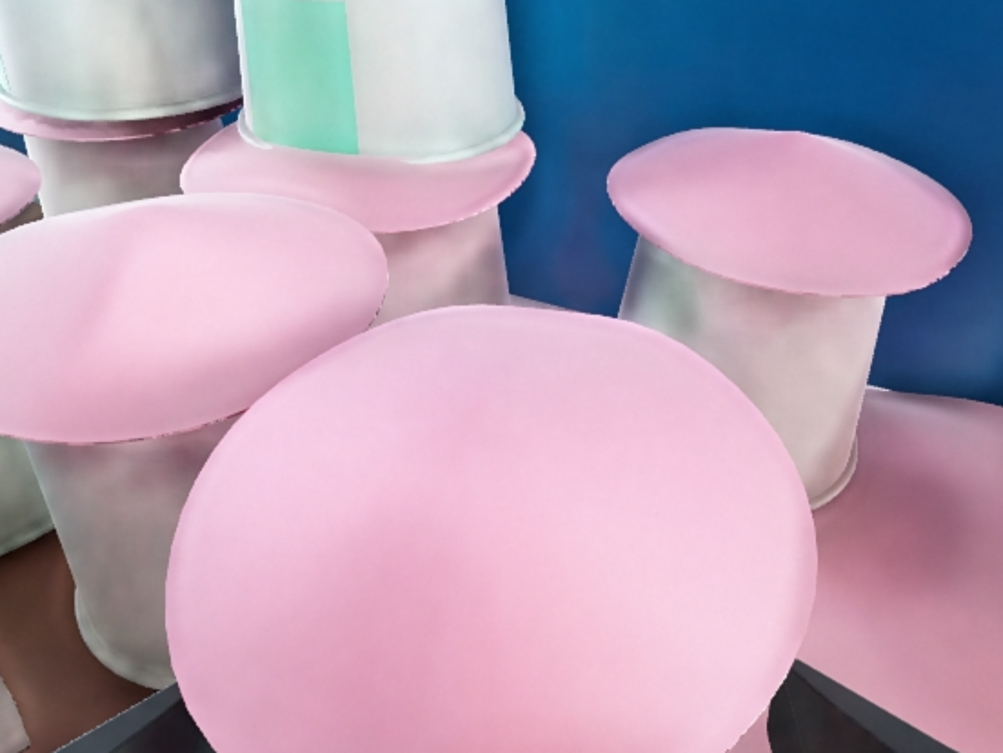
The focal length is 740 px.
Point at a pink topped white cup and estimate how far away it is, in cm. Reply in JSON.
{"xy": [469, 642], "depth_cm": 6.9}
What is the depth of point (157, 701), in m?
0.091
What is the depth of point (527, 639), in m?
0.069
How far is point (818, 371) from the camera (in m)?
0.156
